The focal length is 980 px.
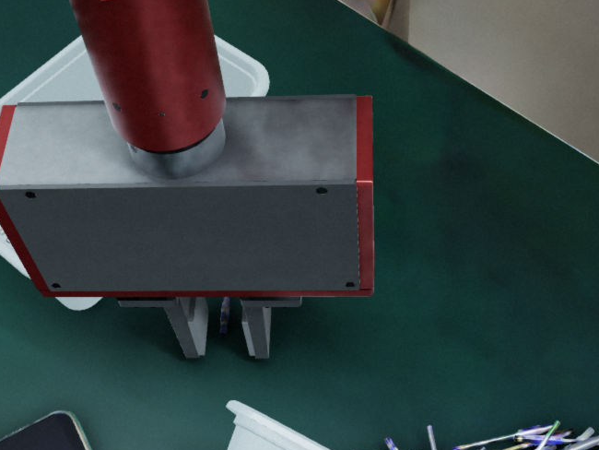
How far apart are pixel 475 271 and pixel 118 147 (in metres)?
0.23

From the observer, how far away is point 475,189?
56.0cm

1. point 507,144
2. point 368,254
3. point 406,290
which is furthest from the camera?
point 507,144

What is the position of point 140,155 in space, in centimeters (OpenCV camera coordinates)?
(-5.9, -2.6, 36.0)

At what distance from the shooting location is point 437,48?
167.3cm

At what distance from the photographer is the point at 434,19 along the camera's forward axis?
5.613 feet

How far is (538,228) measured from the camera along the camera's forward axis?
54.3 centimetres

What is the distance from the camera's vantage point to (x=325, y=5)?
0.65 metres

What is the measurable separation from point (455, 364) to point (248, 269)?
144 mm

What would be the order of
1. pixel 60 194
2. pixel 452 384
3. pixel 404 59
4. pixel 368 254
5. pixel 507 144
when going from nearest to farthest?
pixel 60 194 → pixel 368 254 → pixel 452 384 → pixel 507 144 → pixel 404 59

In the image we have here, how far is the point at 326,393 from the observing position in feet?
1.63

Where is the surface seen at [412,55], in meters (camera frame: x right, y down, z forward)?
(0.071, -0.106, 0.621)

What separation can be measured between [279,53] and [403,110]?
0.09 metres

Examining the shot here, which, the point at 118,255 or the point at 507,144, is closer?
the point at 118,255

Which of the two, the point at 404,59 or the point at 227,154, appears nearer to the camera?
the point at 227,154

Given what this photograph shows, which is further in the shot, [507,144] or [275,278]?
[507,144]

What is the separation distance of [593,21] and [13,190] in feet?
4.86

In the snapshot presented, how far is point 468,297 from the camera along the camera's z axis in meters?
0.52

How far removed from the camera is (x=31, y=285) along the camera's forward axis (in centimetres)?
54.4

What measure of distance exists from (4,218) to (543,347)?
0.28m

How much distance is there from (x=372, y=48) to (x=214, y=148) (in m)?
0.29

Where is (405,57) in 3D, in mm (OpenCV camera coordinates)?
(67, -105, 621)

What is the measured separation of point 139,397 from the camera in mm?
501
